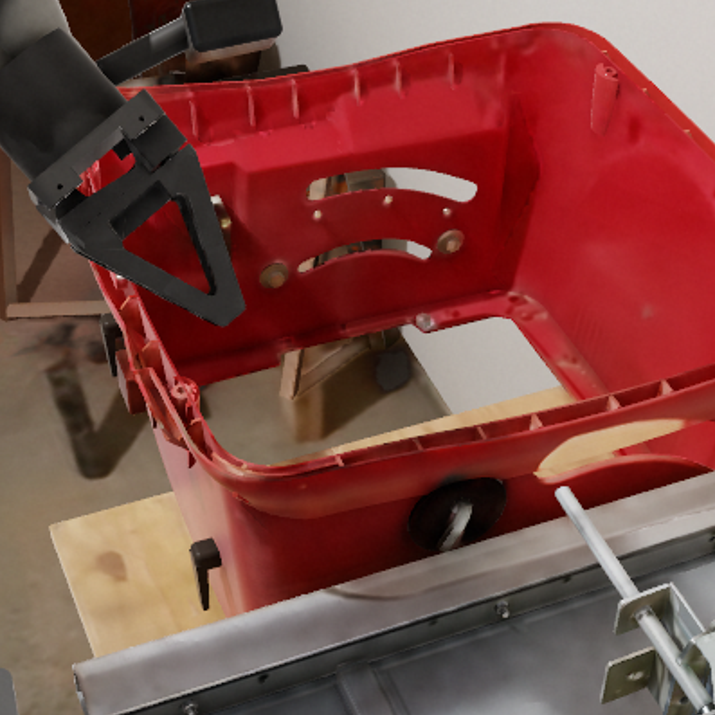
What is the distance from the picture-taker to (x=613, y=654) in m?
0.97

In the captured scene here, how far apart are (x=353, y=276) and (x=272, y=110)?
19.1 cm

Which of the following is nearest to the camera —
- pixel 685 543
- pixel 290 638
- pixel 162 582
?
pixel 290 638

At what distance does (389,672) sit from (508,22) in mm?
1229

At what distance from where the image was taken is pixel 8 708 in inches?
23.26

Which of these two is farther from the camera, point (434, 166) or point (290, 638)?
point (434, 166)

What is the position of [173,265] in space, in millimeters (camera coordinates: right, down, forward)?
(-163, -81, 1322)

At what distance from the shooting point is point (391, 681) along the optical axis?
946mm

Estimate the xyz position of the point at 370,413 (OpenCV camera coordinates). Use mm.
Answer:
(22, 95, 2510)

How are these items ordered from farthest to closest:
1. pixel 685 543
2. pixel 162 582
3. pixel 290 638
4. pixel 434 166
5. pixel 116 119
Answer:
1. pixel 434 166
2. pixel 162 582
3. pixel 685 543
4. pixel 290 638
5. pixel 116 119

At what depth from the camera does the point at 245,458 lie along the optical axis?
242.2 cm

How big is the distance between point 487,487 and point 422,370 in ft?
5.29

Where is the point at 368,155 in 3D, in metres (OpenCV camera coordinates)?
(0.010, -0.179, 1.317)

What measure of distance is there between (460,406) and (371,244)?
1.045ft

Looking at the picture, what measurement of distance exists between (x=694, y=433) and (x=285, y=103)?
0.45m

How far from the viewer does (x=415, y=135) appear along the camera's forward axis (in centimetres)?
132.7

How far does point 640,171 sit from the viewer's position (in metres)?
1.28

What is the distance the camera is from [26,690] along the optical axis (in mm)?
2073

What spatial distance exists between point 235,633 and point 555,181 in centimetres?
64.3

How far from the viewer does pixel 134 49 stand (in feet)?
2.21

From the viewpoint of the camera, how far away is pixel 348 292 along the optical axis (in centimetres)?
141.5

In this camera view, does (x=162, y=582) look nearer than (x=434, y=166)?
Yes
